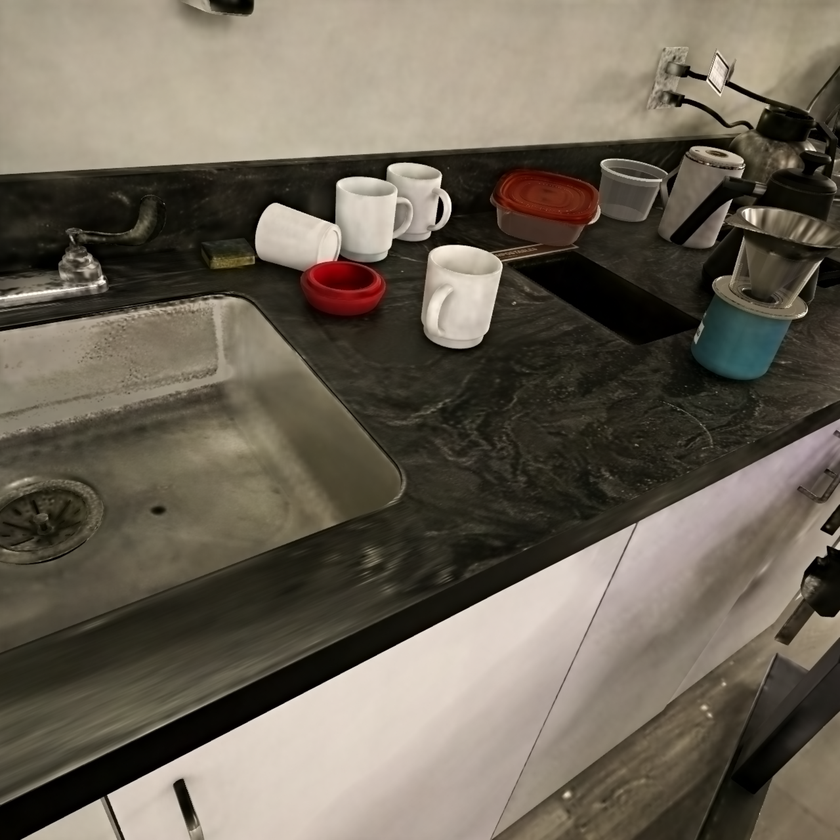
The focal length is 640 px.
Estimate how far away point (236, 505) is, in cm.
67.9
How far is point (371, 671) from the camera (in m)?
0.477
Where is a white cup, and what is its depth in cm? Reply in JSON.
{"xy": [292, 230], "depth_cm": 76.3}
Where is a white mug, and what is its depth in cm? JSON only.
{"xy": [376, 203], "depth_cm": 80.0}
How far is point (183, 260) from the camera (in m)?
0.795
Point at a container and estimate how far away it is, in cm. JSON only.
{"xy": [569, 233], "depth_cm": 96.2}
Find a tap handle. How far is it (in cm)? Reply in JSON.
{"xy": [153, 222], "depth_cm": 67.0}
